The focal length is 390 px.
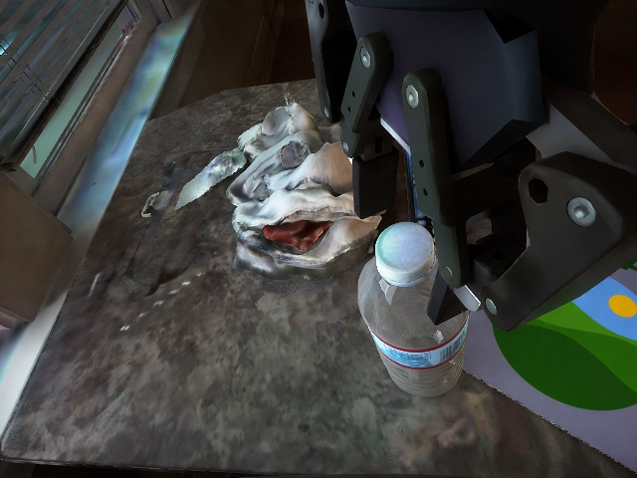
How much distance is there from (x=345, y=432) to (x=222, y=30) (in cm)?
123.5

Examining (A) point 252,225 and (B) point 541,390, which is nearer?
(B) point 541,390

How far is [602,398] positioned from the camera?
0.297 m

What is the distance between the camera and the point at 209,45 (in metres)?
1.108

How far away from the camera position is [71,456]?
13.75 inches

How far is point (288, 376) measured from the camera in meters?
0.354

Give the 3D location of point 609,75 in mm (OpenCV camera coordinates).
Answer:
(973, -547, 1307)

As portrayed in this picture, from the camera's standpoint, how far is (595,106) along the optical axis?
3.07 inches

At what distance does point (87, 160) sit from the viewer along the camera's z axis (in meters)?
0.668

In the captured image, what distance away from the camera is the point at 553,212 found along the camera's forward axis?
0.077 metres

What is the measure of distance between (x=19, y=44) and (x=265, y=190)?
0.392 meters

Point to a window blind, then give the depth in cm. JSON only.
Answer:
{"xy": [111, 14], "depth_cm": 68.4}

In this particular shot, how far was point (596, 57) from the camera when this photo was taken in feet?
4.487

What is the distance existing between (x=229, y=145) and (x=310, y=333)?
0.308 metres

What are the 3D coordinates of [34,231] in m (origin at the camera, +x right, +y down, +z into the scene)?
(-0.367, -0.010, 0.506)

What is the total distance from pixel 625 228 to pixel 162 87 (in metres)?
0.832

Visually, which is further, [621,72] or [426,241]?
[621,72]

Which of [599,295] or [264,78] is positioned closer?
[599,295]
